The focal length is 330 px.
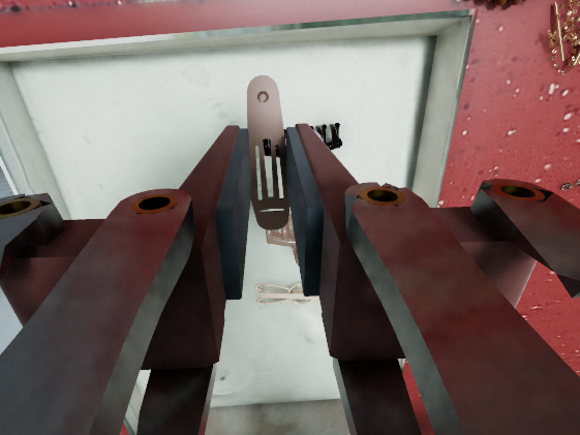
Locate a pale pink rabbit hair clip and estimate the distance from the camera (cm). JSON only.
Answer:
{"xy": [292, 296], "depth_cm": 22.7}

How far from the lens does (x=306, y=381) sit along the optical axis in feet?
0.925

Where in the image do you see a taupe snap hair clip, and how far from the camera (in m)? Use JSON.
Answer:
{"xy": [268, 122], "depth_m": 0.102}

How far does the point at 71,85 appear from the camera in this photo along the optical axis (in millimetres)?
161

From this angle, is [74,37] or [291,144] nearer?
[291,144]

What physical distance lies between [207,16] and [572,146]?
216 millimetres

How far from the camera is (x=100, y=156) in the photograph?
0.179 metres

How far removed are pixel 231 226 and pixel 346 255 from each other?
2.1 centimetres

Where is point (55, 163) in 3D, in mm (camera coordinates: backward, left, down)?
(-179, 133, -30)

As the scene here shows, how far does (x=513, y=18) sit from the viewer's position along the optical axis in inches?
6.49

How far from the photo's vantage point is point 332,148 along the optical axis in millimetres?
172

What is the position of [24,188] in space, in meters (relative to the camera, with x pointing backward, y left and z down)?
(-0.159, 0.134, -0.014)

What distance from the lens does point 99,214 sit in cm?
19.5

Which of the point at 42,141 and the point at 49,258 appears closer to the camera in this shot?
the point at 49,258

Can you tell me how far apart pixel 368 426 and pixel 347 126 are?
0.523 feet

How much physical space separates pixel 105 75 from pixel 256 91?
0.353 ft

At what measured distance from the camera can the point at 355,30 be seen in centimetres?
14.4

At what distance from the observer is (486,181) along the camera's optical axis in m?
0.049

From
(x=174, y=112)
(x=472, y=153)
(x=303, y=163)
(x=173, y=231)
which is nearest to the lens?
(x=173, y=231)
